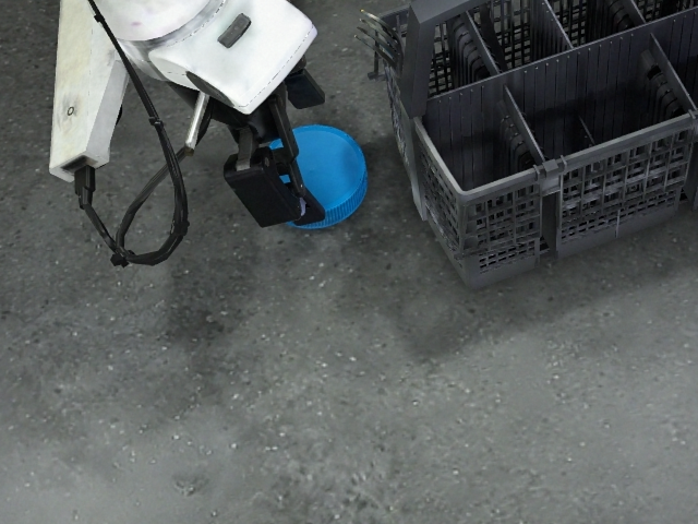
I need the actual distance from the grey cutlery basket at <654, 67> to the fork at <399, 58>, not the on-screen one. 16.8 cm.
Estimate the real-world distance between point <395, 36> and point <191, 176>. 21.7 cm.
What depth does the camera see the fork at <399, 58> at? 107.6 cm.
